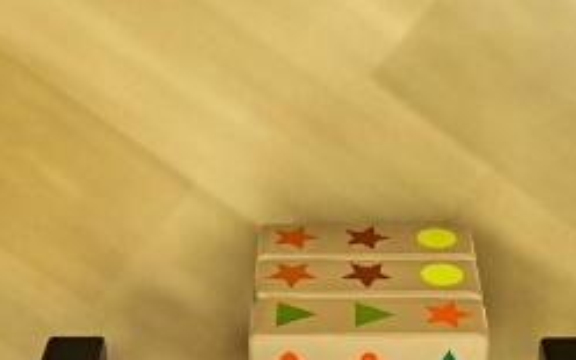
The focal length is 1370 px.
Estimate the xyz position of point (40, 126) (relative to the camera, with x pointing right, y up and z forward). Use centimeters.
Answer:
(-3.4, 0.7, 18.9)

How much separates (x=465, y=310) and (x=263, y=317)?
2.6cm

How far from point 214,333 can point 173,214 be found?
0.068 ft

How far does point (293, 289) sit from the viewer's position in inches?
6.99

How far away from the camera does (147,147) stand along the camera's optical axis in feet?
0.62

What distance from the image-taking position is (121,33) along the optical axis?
0.599 feet

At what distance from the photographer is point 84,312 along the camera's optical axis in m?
0.20

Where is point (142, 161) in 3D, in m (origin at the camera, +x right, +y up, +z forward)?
(-0.020, 0.003, 0.191)

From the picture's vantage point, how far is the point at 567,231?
0.636 feet

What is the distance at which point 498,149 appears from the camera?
189mm

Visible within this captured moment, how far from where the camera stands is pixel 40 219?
0.642 feet

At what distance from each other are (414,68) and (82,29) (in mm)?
45

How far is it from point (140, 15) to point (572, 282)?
0.07 meters

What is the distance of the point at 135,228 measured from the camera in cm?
19.6
